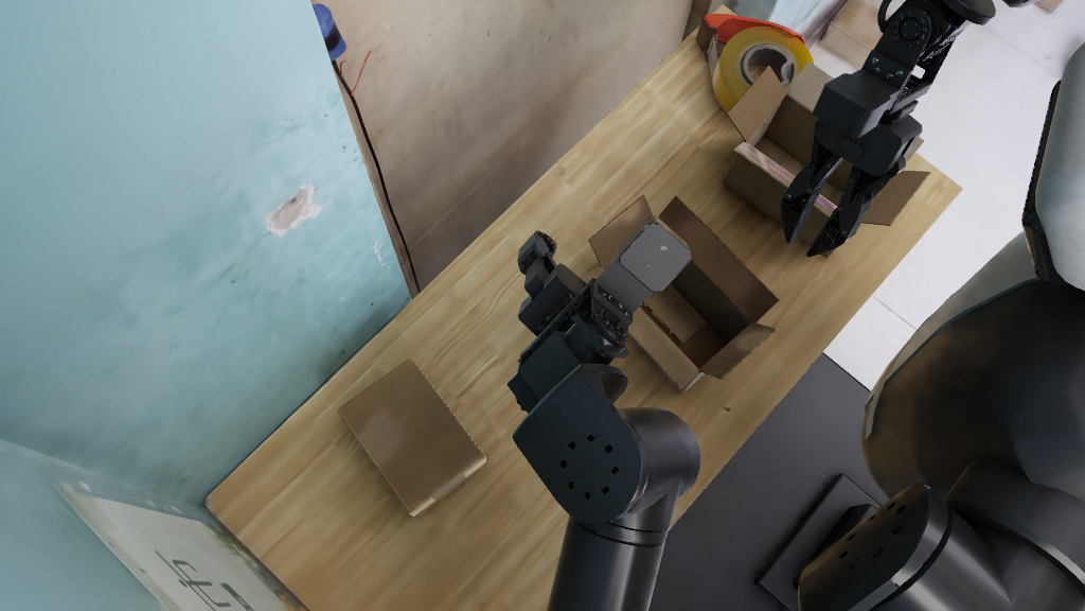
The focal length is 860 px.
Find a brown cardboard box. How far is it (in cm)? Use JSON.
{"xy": [422, 433], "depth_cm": 100.0}
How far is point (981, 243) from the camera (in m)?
2.014
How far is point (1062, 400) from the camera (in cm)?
50.0
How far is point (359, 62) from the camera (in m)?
0.944
